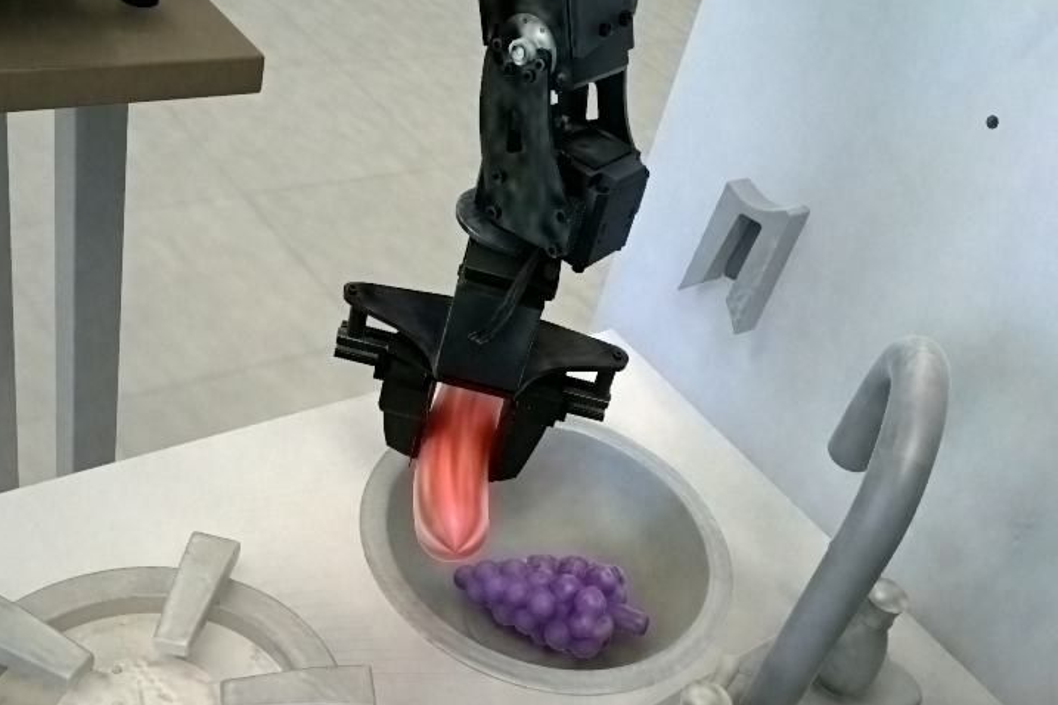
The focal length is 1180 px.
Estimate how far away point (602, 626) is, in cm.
50.5
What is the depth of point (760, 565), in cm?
52.9
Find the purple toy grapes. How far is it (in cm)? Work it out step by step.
Position in the image: (530, 598)
Edge pixels: (456, 570), (649, 626)
Apparent span = √((649 − 456)² + (626 − 570)²) = 201 px
Real span ≈ 9.0 cm
Depth = focal length × real span ÷ apparent span = 1180 × 9.0 ÷ 201 = 52.8 cm
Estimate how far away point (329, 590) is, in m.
0.448
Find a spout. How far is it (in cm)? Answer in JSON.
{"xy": [908, 370], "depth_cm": 38.2}
